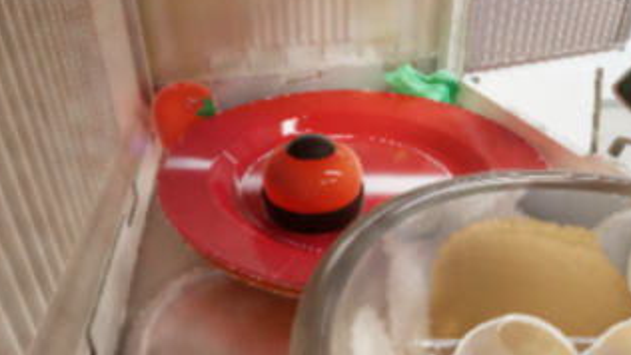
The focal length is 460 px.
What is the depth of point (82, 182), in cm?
22.9
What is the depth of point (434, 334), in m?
0.19
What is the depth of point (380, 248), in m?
0.17
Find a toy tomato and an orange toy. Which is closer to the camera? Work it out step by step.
Toy tomato: at (184, 100), depth ≈ 37.1 cm
Orange toy: at (320, 172), depth ≈ 26.2 cm
Compare the depths: 26.2 < 37.1
Closer: orange toy
